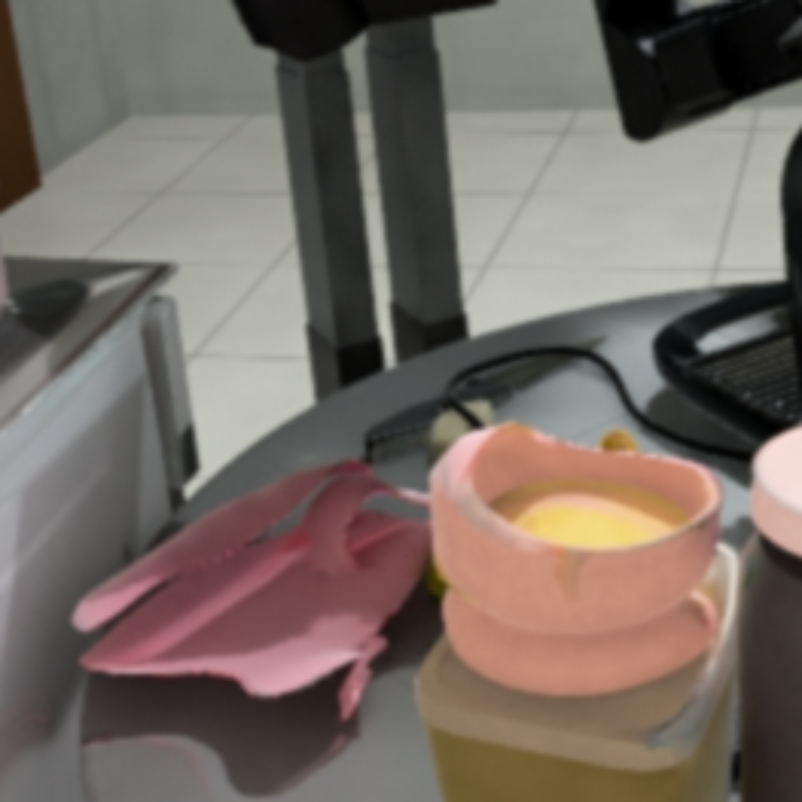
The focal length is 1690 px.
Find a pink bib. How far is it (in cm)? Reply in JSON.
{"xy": [260, 590], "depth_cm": 99.5}
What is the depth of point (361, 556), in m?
0.998
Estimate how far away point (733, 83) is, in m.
1.409
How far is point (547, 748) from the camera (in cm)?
69.4
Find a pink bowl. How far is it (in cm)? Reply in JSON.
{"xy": [541, 568], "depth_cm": 69.2}
